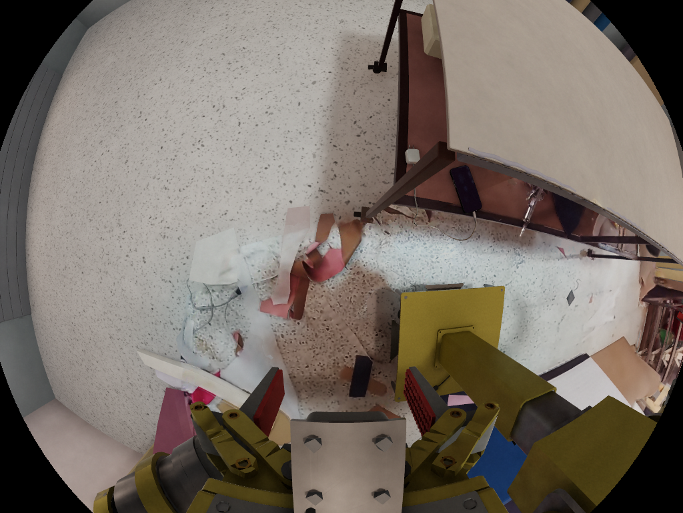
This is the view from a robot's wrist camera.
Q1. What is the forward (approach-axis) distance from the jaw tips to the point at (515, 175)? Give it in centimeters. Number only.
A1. 13

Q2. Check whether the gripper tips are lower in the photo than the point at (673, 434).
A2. no

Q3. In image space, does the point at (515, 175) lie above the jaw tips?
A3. yes

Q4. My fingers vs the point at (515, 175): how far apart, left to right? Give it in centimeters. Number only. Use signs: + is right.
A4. 26

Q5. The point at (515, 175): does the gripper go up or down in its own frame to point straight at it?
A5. up

